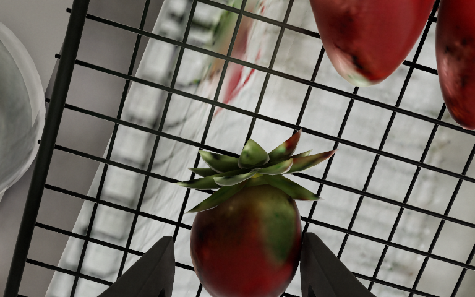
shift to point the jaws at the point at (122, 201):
Left by 0.039 m / up by 0.007 m
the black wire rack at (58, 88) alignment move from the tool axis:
Left by 0.053 m / up by 0.045 m
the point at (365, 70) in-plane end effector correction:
Right by 0.033 m / up by 0.054 m
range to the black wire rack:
0.110 m
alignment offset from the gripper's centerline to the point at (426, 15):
Right by 0.044 m / up by 0.068 m
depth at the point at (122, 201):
0.124 m
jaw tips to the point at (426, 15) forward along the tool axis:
0.009 m
